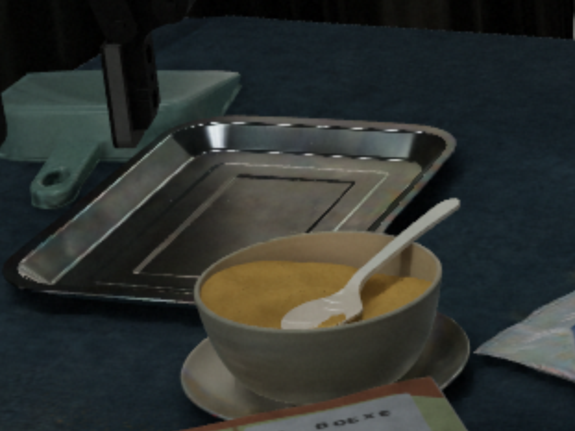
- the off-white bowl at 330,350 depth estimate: 1.3 m
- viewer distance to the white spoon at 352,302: 1.3 m
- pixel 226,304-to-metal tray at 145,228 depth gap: 0.2 m
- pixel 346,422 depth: 1.2 m
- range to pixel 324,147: 1.6 m
